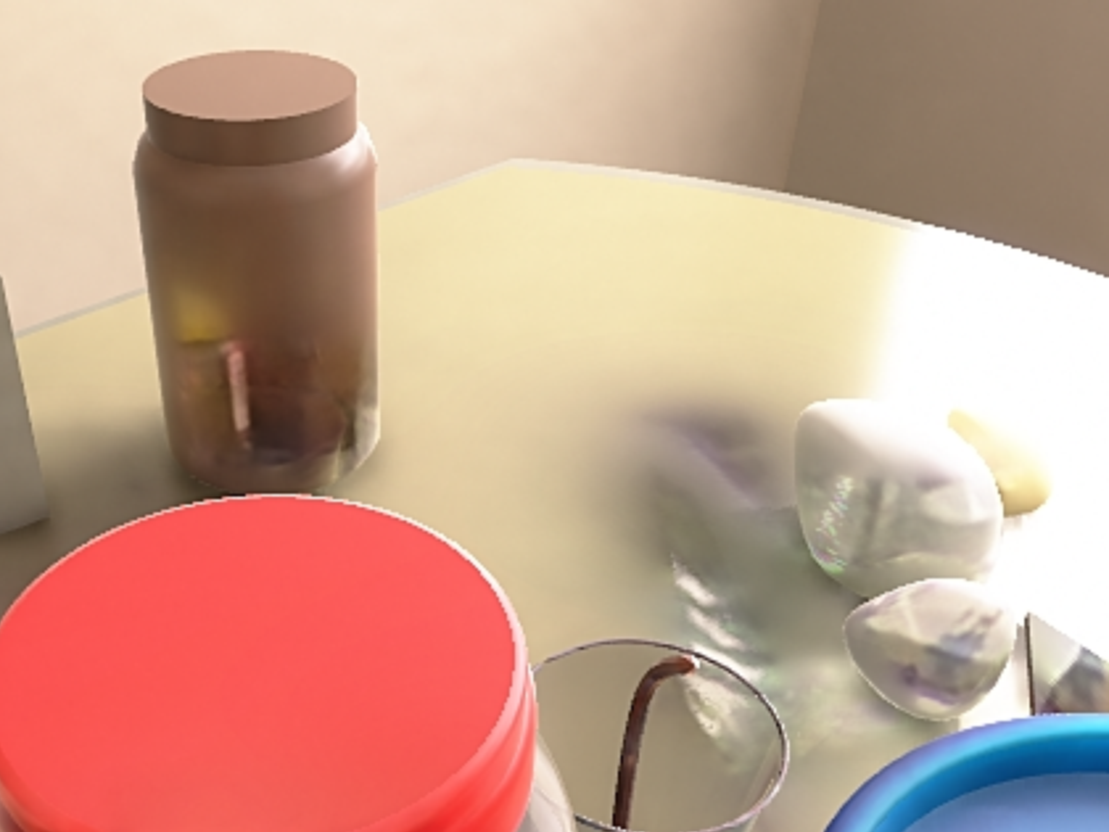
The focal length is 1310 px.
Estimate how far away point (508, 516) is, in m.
0.657
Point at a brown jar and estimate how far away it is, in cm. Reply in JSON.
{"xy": [294, 241], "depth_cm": 58.5}
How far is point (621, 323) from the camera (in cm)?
81.6
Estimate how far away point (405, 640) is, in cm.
27.7
